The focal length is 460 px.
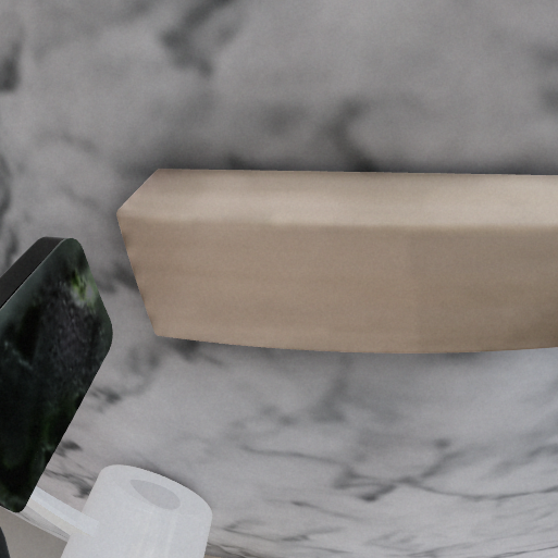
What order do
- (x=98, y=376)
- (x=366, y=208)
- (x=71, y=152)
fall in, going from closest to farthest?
(x=366, y=208), (x=71, y=152), (x=98, y=376)

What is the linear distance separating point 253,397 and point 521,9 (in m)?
0.10

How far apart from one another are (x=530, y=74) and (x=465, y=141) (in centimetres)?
1.4

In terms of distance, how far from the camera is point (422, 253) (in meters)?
0.06

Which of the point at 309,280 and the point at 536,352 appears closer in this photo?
the point at 309,280

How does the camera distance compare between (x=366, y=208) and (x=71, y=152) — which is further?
(x=71, y=152)

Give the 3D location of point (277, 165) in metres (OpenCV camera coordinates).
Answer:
(0.000, -0.018, 0.072)

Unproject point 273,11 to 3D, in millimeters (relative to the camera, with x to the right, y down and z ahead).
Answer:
(-2, -37, 57)

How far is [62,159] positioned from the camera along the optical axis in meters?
0.08

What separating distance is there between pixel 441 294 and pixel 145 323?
0.07 m

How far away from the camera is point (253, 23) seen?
5.9cm

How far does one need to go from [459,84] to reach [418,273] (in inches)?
1.10

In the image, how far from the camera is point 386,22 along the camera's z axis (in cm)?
5.4

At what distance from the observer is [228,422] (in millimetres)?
121

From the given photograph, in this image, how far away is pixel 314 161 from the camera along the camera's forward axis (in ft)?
0.23

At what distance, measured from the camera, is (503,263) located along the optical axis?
5.7 cm

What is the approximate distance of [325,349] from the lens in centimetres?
7.3
